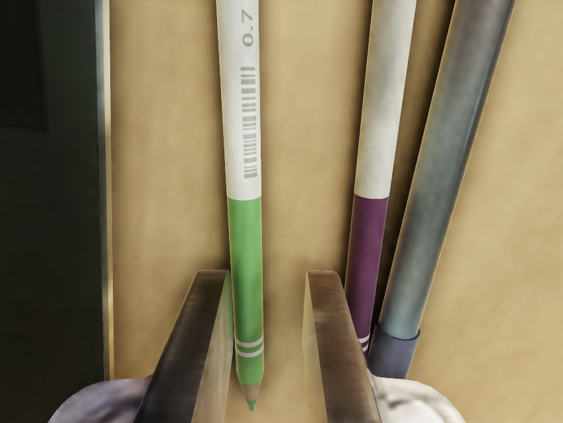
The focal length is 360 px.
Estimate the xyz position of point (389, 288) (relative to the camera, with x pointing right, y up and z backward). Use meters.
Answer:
(0.024, -0.017, -0.080)

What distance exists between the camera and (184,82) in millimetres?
68

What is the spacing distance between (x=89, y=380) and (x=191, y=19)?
0.249 feet

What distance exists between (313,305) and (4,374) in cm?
6.8

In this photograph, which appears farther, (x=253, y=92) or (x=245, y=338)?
(x=245, y=338)

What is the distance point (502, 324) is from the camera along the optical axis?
0.299ft

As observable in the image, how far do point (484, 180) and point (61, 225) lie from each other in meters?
0.08

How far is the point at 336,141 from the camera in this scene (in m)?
0.07

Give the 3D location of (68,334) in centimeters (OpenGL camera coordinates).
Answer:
(-4.3, -2.5, -7.3)

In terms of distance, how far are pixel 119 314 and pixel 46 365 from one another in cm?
1.8

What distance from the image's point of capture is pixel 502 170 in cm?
7.5

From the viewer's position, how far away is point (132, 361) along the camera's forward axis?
9.5 centimetres

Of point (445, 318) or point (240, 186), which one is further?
point (445, 318)

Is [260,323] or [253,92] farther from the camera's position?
[260,323]

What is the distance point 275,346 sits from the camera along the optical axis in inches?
3.68

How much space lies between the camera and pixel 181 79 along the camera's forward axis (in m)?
0.07

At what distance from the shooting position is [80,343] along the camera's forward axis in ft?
0.24

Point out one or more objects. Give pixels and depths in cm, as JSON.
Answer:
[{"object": "dark pen", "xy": [414, 244], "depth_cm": 7.2}, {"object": "purple pencil", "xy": [362, 256], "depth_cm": 7.5}, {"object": "green white pencil", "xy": [247, 207], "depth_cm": 7.1}]
